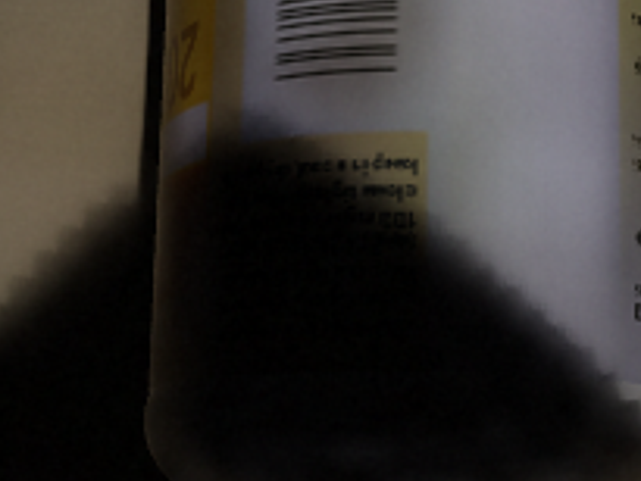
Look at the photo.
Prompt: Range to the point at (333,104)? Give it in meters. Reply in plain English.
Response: Looking through the camera, the point at (333,104) is about 0.136 m away.

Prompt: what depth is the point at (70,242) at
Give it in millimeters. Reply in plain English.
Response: Relative to the camera, the point at (70,242) sits at a depth of 193 mm.

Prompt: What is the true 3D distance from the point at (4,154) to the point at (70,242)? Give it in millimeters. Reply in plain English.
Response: The distance of the point at (4,154) from the point at (70,242) is about 14 mm.

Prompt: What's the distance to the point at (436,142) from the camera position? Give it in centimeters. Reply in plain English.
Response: Seen from the camera, the point at (436,142) lies at a depth of 13.3 cm.

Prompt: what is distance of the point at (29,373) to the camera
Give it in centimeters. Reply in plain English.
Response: The z-distance from the camera to the point at (29,373) is 19.0 cm.

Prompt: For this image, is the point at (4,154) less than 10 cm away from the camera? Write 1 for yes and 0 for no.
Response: 0

